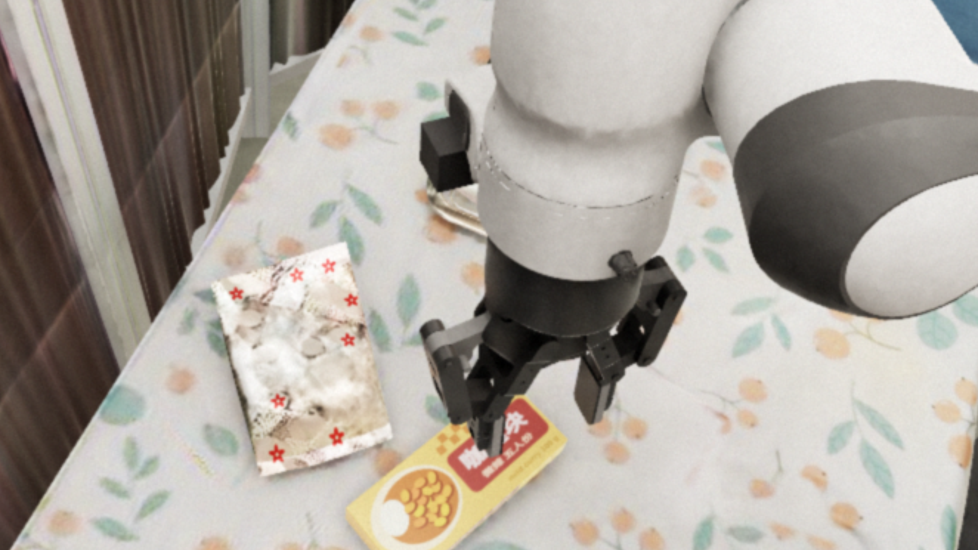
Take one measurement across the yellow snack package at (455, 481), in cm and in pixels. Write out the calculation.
Actual size ≈ 6.5 cm
Endpoints: (424, 444), (487, 517)
Apparent size = √((487 − 424)² + (517 − 444)²) = 96 px
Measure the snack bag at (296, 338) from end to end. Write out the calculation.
Actual size ≈ 14.7 cm
Endpoints: (278, 263), (327, 460)
Apparent size = √((327 − 278)² + (460 − 263)²) = 203 px
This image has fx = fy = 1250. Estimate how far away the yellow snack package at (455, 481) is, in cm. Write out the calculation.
Depth = focal length × actual size ÷ apparent size = 1250 × 6.5 ÷ 96 = 84.6 cm
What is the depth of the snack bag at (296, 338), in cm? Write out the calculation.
Depth = focal length × actual size ÷ apparent size = 1250 × 14.7 ÷ 203 = 90.5 cm
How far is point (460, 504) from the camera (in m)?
0.85
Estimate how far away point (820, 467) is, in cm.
91.4
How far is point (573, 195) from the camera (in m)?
0.50
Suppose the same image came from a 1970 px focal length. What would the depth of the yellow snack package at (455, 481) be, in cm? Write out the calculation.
Depth = focal length × actual size ÷ apparent size = 1970 × 6.5 ÷ 96 = 133.4 cm
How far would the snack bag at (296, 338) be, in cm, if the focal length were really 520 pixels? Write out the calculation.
Depth = focal length × actual size ÷ apparent size = 520 × 14.7 ÷ 203 = 37.7 cm
